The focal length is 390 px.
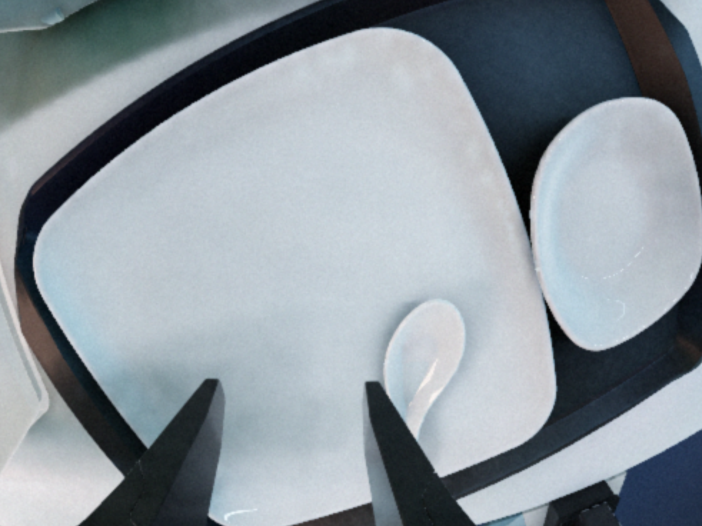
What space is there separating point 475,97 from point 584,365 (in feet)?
0.582

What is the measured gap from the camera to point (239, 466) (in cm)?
21.0

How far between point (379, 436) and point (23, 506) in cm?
44.7

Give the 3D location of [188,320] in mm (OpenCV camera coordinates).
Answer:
(-84, 29, 185)

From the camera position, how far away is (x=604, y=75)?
17.0 centimetres

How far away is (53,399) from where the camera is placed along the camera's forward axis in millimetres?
209

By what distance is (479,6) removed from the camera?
16.0 cm

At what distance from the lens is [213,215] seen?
17.2cm

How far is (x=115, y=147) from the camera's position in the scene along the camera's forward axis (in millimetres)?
162

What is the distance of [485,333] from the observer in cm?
19.4

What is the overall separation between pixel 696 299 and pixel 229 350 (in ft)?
1.011

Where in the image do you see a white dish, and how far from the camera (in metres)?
(642, 190), 0.183 metres

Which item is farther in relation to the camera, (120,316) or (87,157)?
(120,316)

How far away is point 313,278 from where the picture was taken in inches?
7.18

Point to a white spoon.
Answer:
(441,319)

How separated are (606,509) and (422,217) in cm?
28.5

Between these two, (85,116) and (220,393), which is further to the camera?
(85,116)

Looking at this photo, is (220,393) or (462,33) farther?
(462,33)

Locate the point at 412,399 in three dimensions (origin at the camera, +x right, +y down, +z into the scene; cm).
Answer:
(3.5, 7.5, 20.3)
